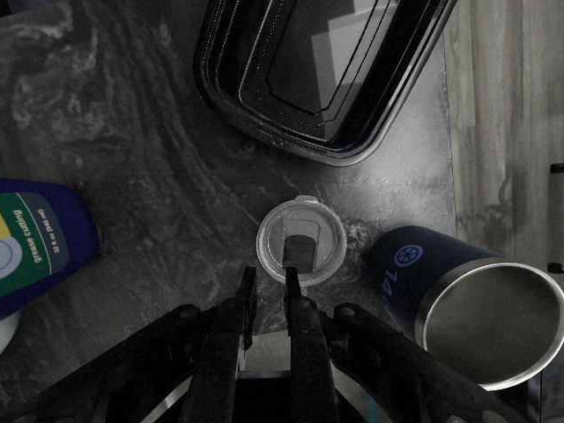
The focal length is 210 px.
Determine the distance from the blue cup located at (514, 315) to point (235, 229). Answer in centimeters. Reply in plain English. In the real scene, the blue cup located at (514, 315) and point (235, 229) are separated by 23.7 cm, point to point.
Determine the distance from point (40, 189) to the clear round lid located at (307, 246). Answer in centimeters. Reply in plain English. In the real scene, point (40, 189) and the clear round lid located at (307, 246) are separated by 24.4 cm, point to point.
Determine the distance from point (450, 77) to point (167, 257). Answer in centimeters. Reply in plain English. In the real scene, point (450, 77) and point (167, 257) are separated by 137.6 cm, point to point.
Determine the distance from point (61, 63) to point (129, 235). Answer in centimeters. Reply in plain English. In the real scene, point (61, 63) and point (129, 235) are separated by 17.2 cm, point to point.
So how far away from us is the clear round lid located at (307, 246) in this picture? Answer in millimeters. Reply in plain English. The depth of the clear round lid located at (307, 246) is 219 mm.
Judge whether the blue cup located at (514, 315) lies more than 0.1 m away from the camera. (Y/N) Y.
